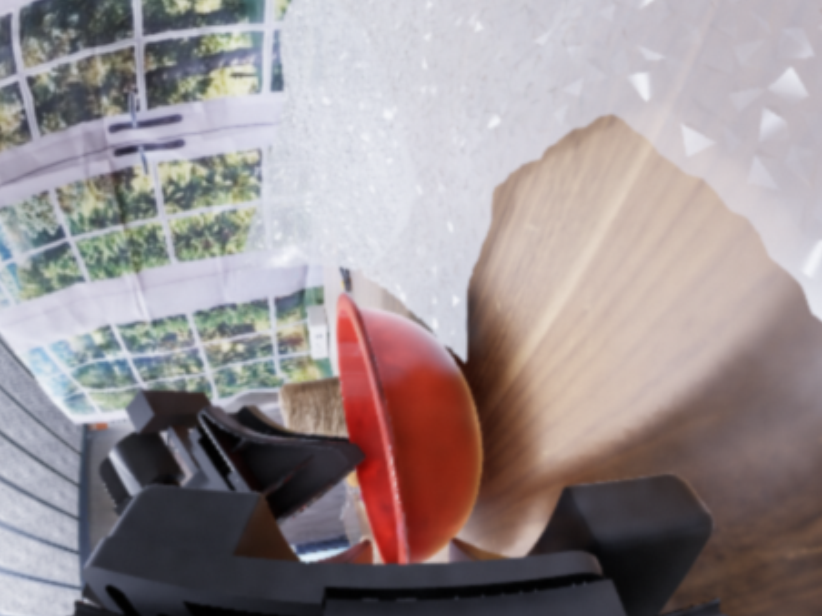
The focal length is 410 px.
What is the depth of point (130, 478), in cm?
29.2
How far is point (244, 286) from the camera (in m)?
0.866
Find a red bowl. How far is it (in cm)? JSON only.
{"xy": [408, 502], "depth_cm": 15.6}
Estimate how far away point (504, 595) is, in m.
0.035
